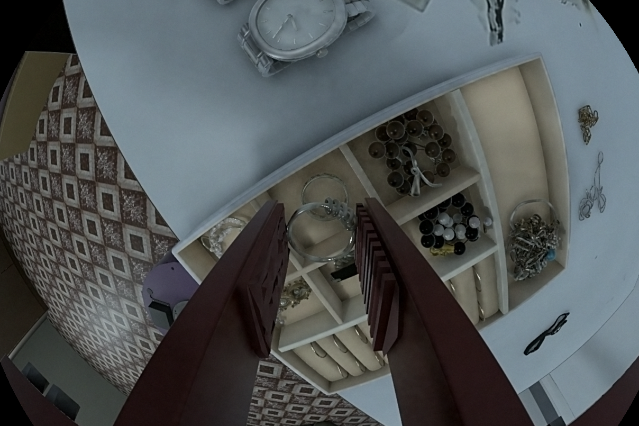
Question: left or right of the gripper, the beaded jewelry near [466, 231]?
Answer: Going by the photo, right.

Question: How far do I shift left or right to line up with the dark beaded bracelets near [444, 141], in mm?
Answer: Roughly 55mm to the right for the dark beaded bracelets near [444, 141].

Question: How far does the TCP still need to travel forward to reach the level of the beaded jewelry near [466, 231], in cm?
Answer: 2.1cm along the approach axis.

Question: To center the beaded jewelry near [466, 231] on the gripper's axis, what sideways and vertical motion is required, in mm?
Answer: In the end effector's frame, pointing the fingers straight at the beaded jewelry near [466, 231] calls for a shift of 71mm to the right and 11mm down.

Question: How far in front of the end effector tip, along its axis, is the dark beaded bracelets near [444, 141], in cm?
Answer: The dark beaded bracelets near [444, 141]: 2.8cm.

